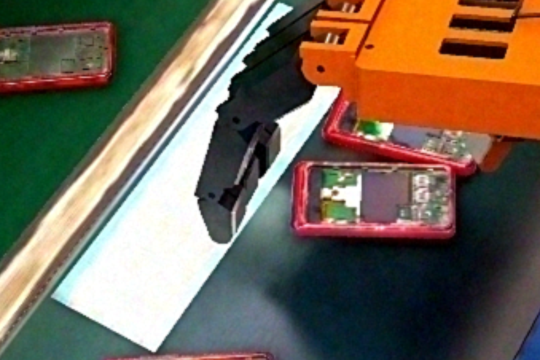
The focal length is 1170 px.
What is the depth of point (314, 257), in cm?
87.0
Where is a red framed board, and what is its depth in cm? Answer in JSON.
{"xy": [360, 209], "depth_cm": 88.0}
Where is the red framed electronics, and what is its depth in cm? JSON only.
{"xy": [80, 46], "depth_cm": 98.4}
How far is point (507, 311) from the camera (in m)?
0.840
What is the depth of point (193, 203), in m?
0.897
